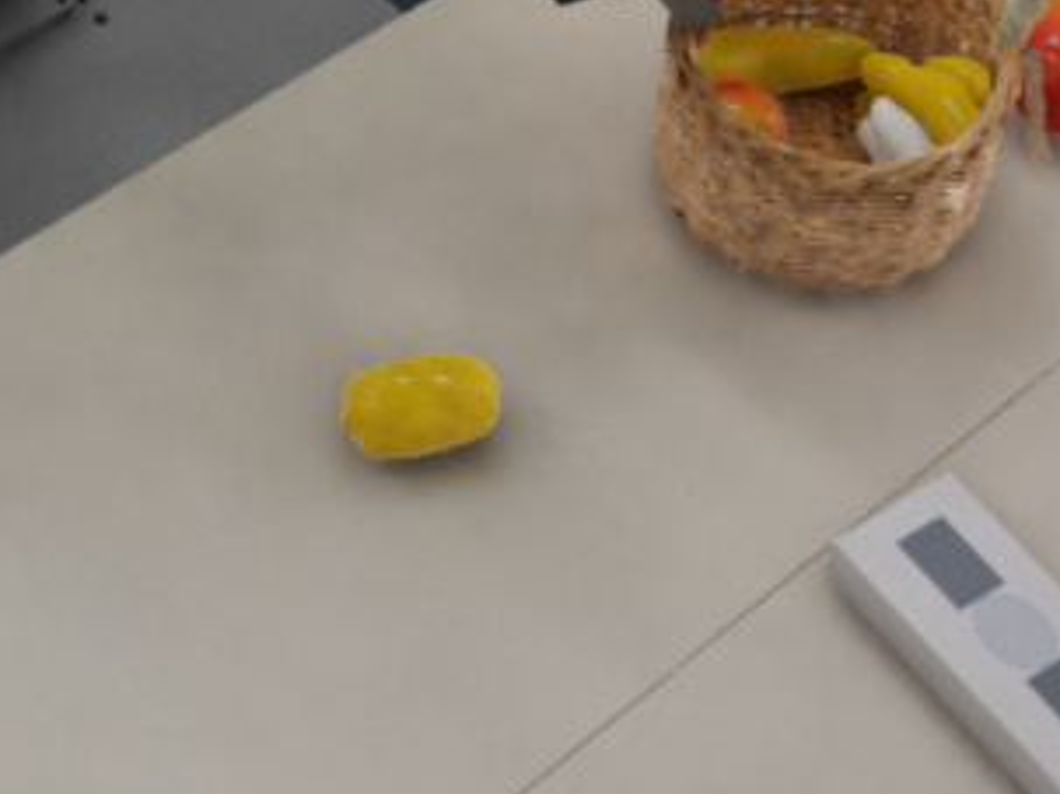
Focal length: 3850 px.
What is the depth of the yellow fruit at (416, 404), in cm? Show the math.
Physical size ≈ 8.2 cm
Opposite edges: (339, 420), (499, 388)
Apparent size = √((499 − 339)² + (420 − 388)²) = 163 px
Depth = focal length × physical size / apparent size = 3850 × 8.2 / 163 = 193.7 cm
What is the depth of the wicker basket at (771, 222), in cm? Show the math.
Physical size ≈ 20.5 cm
Opposite edges: (665, 48), (1042, 72)
Apparent size = √((1042 − 665)² + (72 − 48)²) = 378 px
Depth = focal length × physical size / apparent size = 3850 × 20.5 / 378 = 208.8 cm
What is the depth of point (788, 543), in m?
1.940
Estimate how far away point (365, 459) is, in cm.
194.5
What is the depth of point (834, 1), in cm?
213.0
